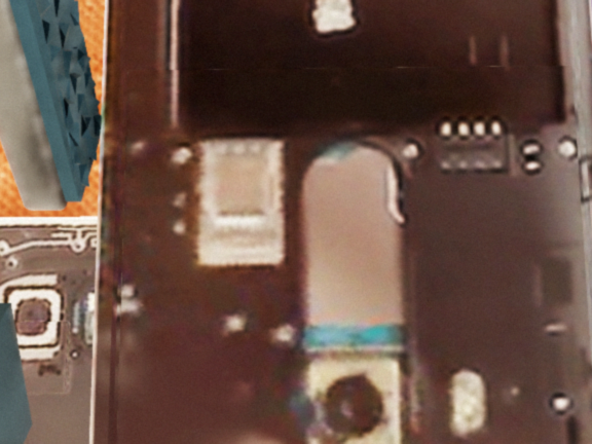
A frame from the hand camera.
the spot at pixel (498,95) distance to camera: 5.0 inches
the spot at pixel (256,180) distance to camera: 5.0 inches
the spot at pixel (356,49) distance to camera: 5.1 inches
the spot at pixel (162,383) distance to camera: 4.8 inches
